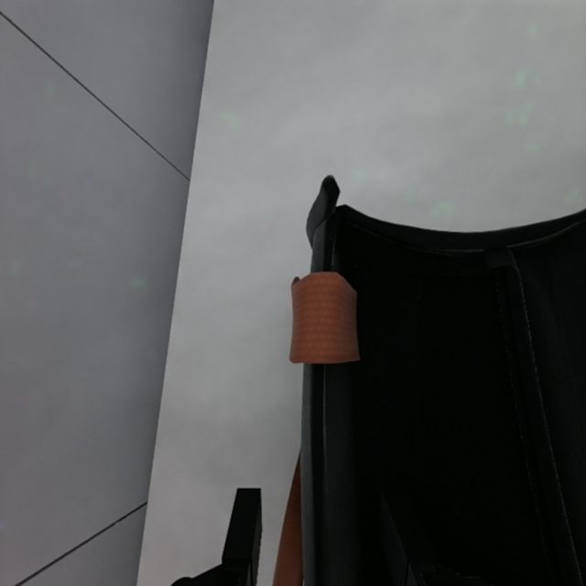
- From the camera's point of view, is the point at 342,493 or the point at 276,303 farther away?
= point at 276,303
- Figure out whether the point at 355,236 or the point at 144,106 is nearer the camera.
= point at 355,236
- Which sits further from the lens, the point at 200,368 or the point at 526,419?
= point at 200,368
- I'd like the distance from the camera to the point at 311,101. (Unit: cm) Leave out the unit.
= 30
